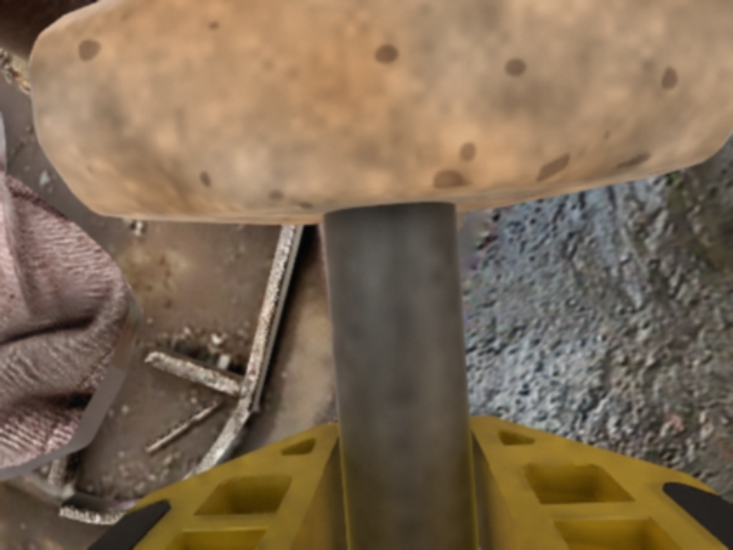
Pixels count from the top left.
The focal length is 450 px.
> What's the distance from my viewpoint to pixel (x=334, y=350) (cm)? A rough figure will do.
Around 8 cm.
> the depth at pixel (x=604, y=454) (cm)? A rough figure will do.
Around 7 cm.
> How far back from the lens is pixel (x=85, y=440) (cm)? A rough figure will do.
Around 16 cm.
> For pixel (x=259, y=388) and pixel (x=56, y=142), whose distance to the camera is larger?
Pixel (x=259, y=388).
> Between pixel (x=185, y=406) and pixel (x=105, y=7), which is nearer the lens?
Pixel (x=105, y=7).
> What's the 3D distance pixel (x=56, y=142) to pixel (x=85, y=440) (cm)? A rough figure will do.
Around 14 cm.
